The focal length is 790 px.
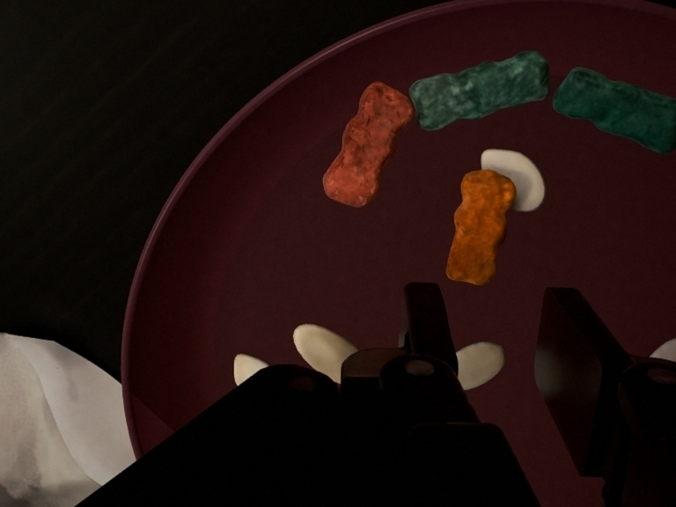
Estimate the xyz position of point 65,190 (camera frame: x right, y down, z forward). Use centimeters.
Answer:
(-6.7, -1.6, 19.6)

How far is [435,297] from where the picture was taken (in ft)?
0.51

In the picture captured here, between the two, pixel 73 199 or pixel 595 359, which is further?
pixel 73 199

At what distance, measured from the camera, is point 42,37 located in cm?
18.4

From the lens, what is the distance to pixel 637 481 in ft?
0.37

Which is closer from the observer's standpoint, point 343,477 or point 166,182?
point 343,477

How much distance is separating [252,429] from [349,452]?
18 mm

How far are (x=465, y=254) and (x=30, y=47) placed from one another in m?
0.11

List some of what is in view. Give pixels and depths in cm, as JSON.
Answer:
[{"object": "green sweet", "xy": [507, 88], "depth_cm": 17.4}, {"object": "red gummy candy", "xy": [373, 133], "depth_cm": 17.8}, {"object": "orange sweet", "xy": [492, 194], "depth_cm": 18.1}]

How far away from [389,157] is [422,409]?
8.3 cm

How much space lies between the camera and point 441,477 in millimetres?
89

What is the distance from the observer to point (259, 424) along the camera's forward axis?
0.11 metres

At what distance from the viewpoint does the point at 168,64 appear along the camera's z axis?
0.608 feet

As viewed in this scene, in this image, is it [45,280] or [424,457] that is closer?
[424,457]

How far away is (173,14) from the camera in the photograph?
0.595 feet

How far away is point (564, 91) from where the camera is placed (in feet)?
0.58

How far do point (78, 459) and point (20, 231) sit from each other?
6.1cm

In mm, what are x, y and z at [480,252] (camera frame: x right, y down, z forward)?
(34, 0, 188)
